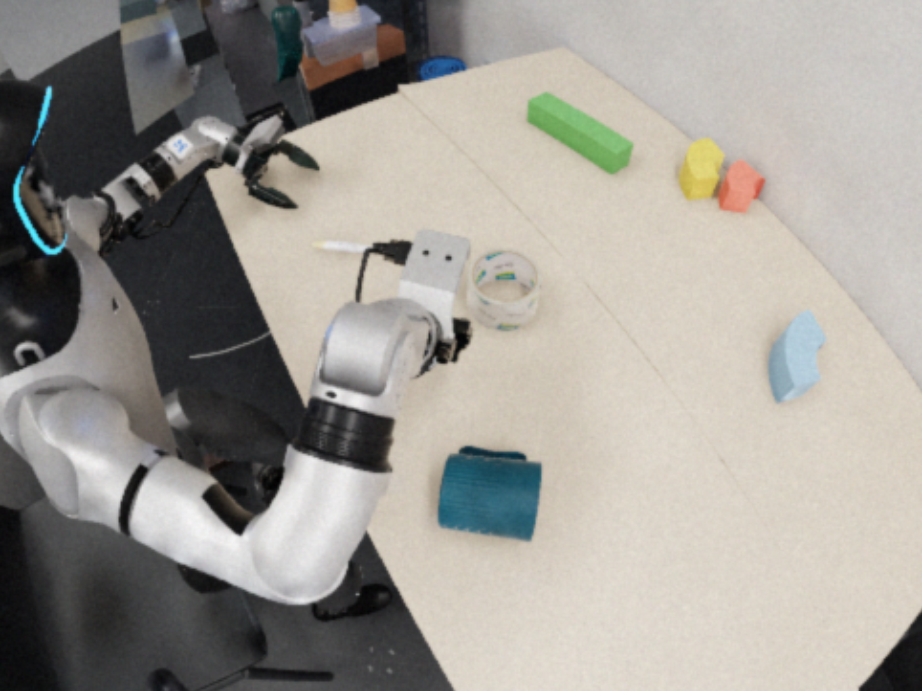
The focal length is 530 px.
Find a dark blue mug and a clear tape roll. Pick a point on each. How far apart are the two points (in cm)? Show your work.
Dark blue mug: pixel (484, 479), depth ≈ 49.0 cm
Clear tape roll: pixel (523, 311), depth ≈ 61.7 cm
Gap in the image plane ≈ 19.1 cm
Depth gap = 61.7 - 49.0 = 12.7 cm
Straight-line distance = √(gap in the image plane² + depth gap²) = √(19.1² + 12.7²) = 22.9 cm
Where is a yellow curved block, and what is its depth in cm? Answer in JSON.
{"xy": [699, 157], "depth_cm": 71.7}
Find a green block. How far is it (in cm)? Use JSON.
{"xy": [611, 161], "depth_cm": 74.5}
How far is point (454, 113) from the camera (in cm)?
85.4
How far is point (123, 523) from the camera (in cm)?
30.8
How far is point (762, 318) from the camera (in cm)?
64.0
